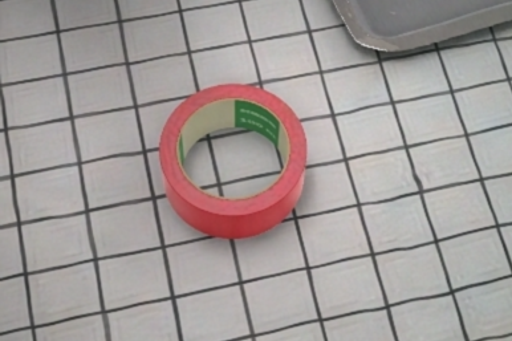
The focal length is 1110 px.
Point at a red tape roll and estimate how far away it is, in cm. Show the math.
Position in the image: (190, 125)
Endpoints: (232, 83), (232, 238)
Size in the image = 238 − 83 = 155 px
Real size ≈ 11.0 cm
Distance = focal length × real size / size in the image = 1110 × 11.0 / 155 = 78.8 cm
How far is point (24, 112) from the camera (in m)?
0.820
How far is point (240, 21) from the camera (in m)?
0.872
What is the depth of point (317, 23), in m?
0.877
